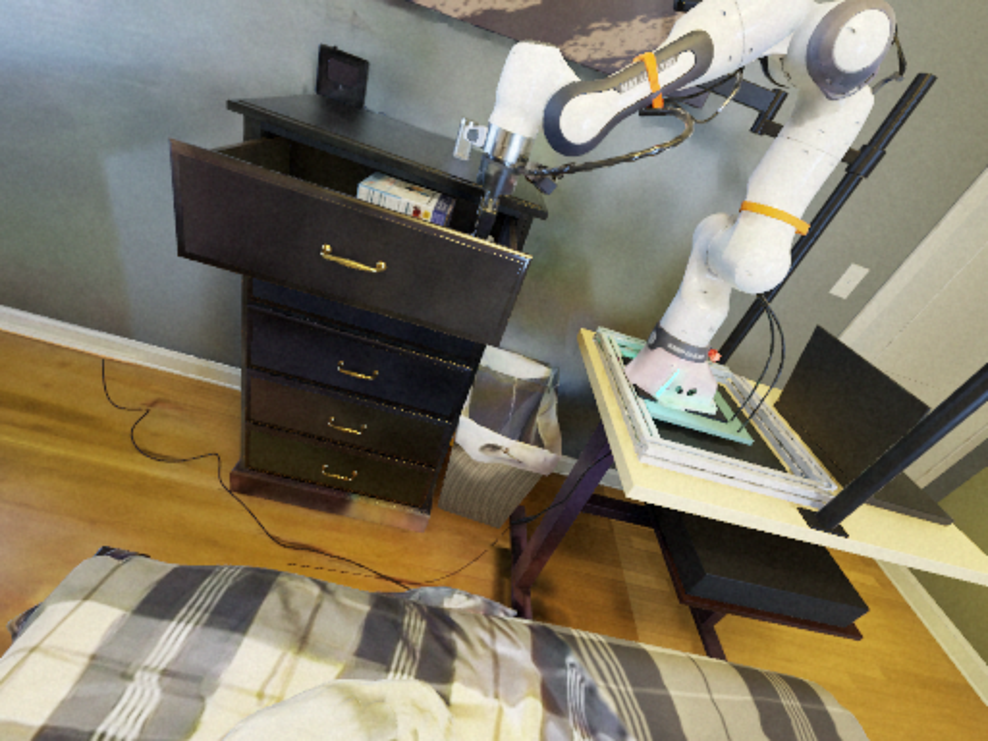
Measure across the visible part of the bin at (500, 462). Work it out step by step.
Actual size ≈ 66.8 cm
Edges: (481, 522), (536, 359)
Apparent size = √((536 − 481)² + (522 − 359)²) = 172 px
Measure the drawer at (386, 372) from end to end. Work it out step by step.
Actual size ≈ 58.9 cm
Edges: (247, 334), (463, 393)
Apparent size = √((463 − 247)² + (393 − 334)²) = 224 px
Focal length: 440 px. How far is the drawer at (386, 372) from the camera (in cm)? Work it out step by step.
Depth = focal length × actual size / apparent size = 440 × 58.9 / 224 = 115.7 cm
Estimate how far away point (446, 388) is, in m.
1.231
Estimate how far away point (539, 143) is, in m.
1.328
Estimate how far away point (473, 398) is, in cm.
179.3
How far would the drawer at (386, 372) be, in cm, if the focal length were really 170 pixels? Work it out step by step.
Depth = focal length × actual size / apparent size = 170 × 58.9 / 224 = 44.7 cm
